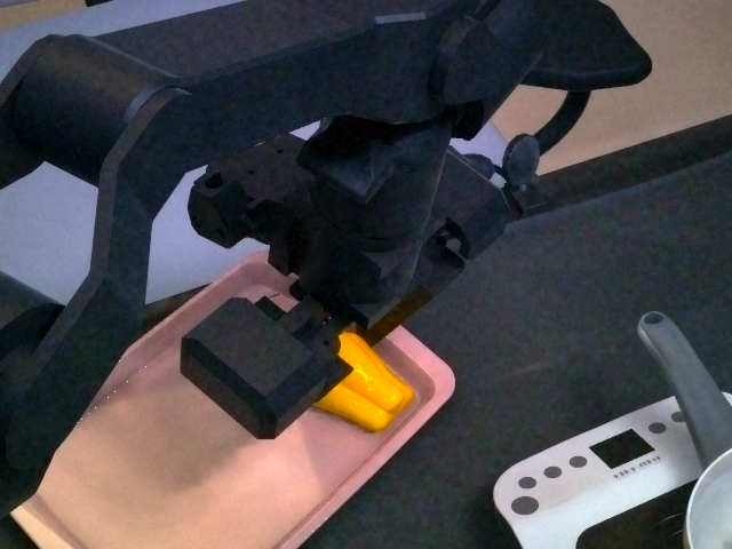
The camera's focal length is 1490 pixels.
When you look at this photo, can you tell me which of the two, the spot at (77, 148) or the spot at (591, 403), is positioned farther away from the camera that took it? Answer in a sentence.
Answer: I'd go with the spot at (591, 403).
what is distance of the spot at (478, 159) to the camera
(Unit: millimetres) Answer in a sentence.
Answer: The spot at (478, 159) sits about 882 mm away.
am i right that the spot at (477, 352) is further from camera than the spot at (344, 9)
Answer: yes
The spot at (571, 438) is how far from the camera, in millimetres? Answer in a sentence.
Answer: I'd estimate 767 mm.
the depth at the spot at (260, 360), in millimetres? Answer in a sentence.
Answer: The camera is 684 mm from the spot at (260, 360).
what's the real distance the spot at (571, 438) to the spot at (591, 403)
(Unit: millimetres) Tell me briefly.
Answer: About 47 mm, straight-line.
